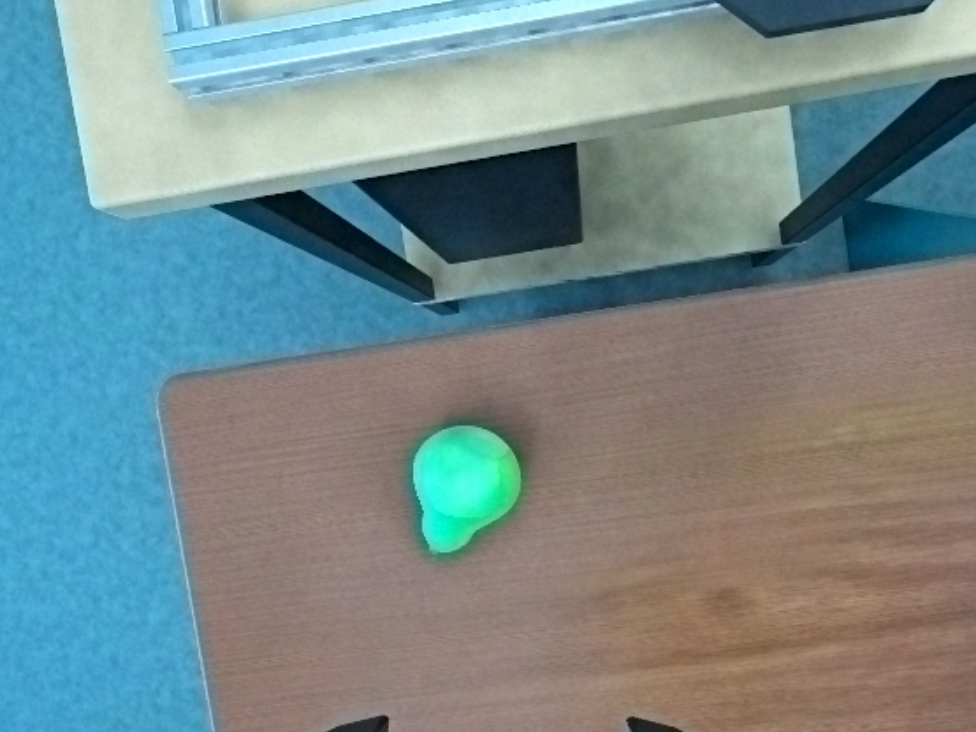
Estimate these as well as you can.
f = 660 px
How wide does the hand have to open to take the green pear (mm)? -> about 38 mm
